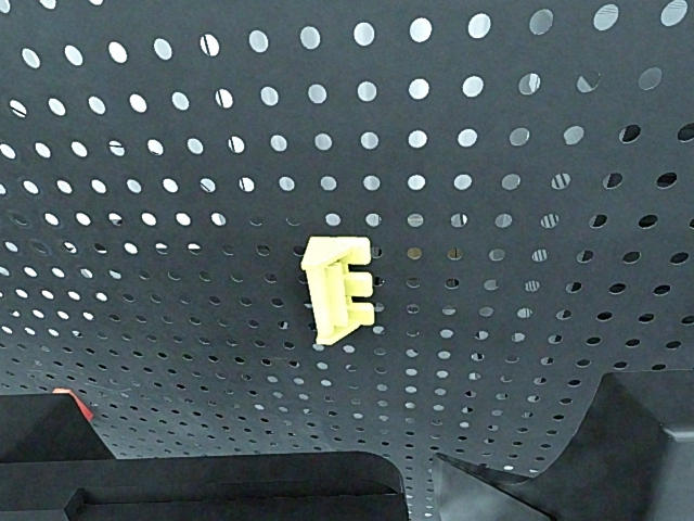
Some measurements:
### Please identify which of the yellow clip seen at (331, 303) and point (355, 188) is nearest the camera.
Point (355, 188) is nearer the lens.

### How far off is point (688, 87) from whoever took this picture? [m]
Approximately 0.114 m.

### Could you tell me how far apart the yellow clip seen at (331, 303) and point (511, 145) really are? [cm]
Close to 9.1 cm.

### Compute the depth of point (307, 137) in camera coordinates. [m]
It's 0.139 m away.

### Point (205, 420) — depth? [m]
Approximately 0.283 m.

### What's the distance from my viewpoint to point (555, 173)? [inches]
Roughly 5.3 in.

